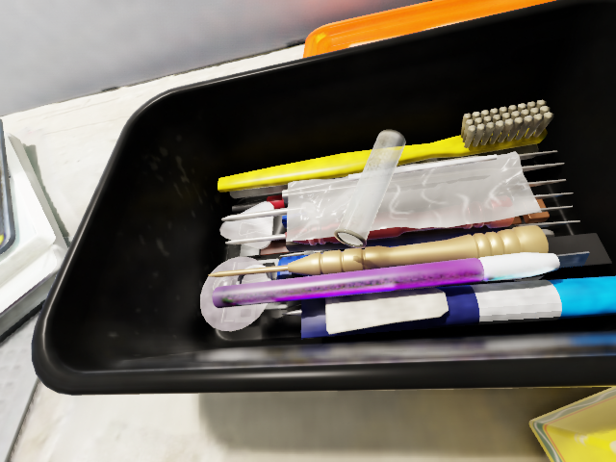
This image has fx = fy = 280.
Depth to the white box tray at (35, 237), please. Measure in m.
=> approx. 0.169 m
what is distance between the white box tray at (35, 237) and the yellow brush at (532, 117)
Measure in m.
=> approx. 0.251 m
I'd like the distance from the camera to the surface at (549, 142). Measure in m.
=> approx. 0.122 m
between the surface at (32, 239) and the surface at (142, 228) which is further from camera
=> the surface at (32, 239)
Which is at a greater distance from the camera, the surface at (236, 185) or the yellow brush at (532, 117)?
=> the surface at (236, 185)
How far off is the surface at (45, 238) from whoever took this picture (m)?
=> approx. 0.172 m
